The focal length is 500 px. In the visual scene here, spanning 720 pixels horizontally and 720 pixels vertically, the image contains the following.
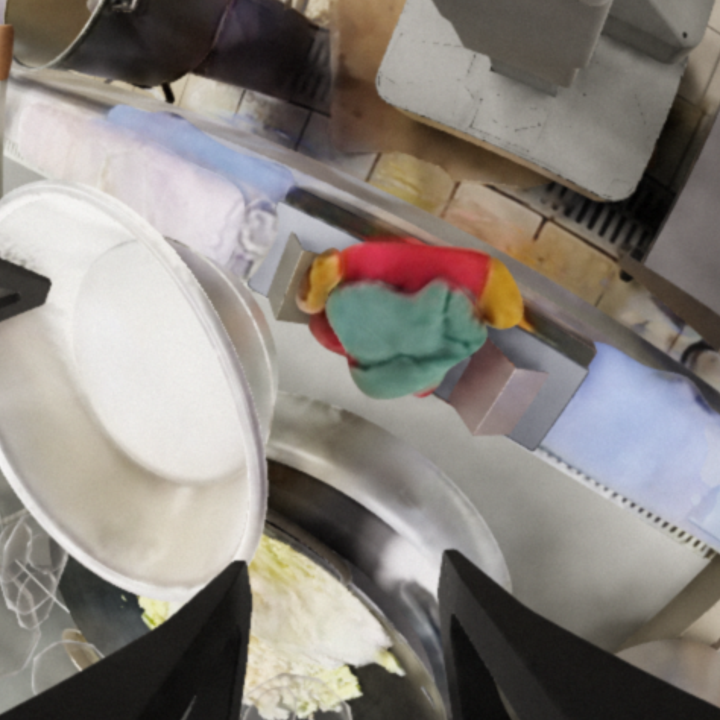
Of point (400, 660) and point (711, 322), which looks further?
point (711, 322)

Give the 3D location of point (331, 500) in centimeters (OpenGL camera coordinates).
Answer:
(-2.4, -12.0, -41.6)

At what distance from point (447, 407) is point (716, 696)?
38.9 cm

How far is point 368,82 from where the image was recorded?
104.9cm

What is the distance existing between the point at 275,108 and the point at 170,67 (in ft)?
1.357

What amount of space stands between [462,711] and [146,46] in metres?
0.915

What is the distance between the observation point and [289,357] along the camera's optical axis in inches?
19.51

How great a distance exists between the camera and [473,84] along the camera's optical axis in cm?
76.7

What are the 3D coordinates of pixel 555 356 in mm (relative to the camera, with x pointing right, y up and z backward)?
(135, 3, -330)

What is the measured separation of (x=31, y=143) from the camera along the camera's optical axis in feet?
1.378

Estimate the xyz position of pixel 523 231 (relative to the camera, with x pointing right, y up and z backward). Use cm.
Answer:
(36.4, 28.6, -105.2)

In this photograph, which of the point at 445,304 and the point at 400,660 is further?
the point at 400,660

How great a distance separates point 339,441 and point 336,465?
0.026 m

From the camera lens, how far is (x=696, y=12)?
19.86 inches

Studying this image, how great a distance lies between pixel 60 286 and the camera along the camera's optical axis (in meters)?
0.209

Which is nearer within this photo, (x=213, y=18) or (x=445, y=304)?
(x=445, y=304)

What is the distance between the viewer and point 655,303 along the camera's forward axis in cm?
99.1

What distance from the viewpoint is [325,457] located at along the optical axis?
1.429ft

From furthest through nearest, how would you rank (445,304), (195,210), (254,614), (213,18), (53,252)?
(213,18)
(254,614)
(195,210)
(445,304)
(53,252)

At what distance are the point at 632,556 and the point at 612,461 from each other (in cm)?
17.1

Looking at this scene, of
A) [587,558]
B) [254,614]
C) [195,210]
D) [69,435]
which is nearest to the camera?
[69,435]

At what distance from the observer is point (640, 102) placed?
67.8 centimetres

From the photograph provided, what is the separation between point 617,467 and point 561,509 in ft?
0.381
